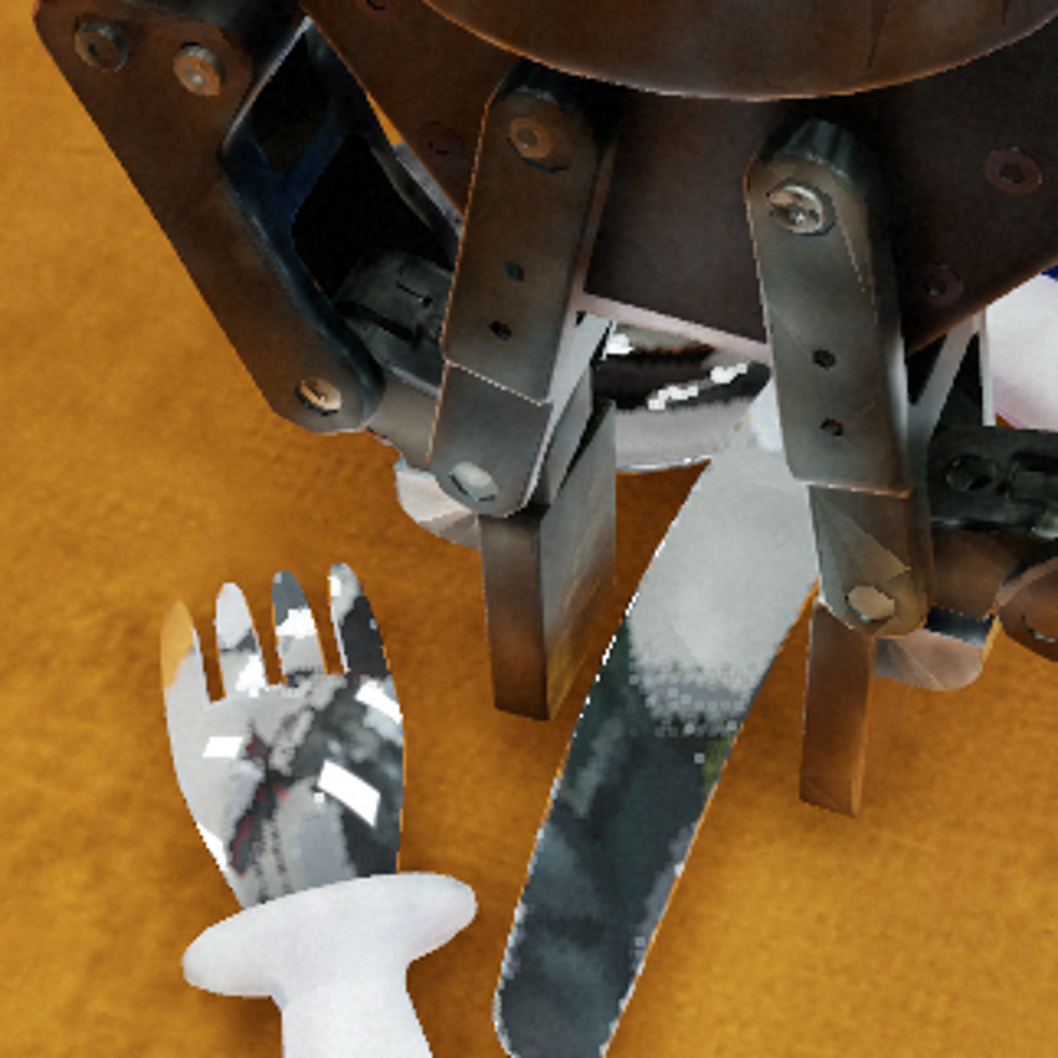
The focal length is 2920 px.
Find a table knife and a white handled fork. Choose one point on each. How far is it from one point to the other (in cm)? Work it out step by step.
Table knife: pixel (551, 1003), depth ≈ 31.4 cm
White handled fork: pixel (299, 820), depth ≈ 32.9 cm
Gap across the image ≈ 3.4 cm
Depth gap = 32.9 - 31.4 = 1.5 cm
Total distance = √(gap across the image² + depth gap²) = √(3.4² + 1.5²) = 3.7 cm
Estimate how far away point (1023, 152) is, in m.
0.26
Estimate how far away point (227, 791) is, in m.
0.33
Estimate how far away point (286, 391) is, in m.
0.32
